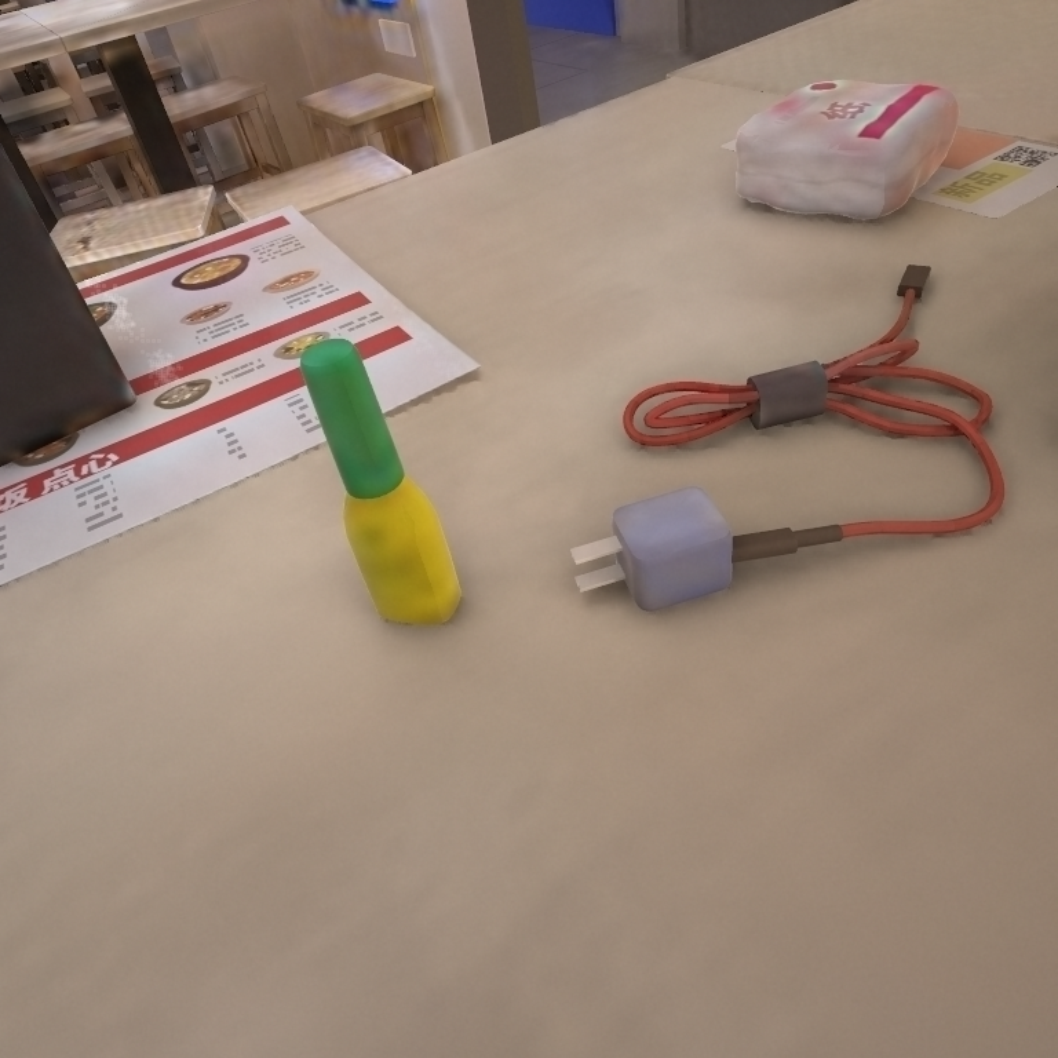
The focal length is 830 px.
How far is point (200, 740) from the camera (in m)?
0.257
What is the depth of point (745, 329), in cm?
38.5
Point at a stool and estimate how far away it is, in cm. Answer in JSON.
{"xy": [372, 105], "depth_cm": 197.2}
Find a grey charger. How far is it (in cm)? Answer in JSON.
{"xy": [655, 564], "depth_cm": 25.2}
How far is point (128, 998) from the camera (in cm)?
20.2
